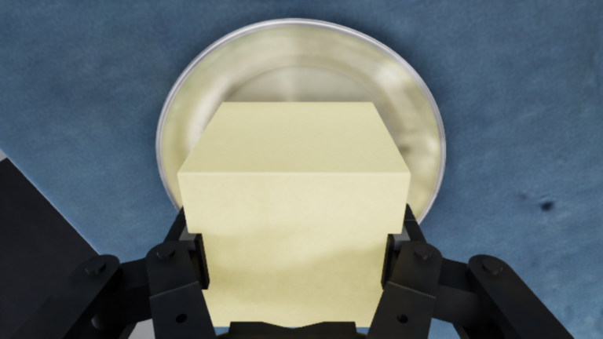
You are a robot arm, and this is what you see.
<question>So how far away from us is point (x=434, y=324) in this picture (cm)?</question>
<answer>approx. 24.5 cm</answer>
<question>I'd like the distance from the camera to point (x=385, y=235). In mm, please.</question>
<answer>approx. 117 mm</answer>
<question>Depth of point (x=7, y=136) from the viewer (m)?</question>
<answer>approx. 0.179 m</answer>
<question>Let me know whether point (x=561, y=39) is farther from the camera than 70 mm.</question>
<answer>yes</answer>
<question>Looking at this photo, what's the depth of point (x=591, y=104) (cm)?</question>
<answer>approx. 16.9 cm</answer>
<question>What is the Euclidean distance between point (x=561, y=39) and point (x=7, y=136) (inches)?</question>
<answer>approx. 10.4 in</answer>
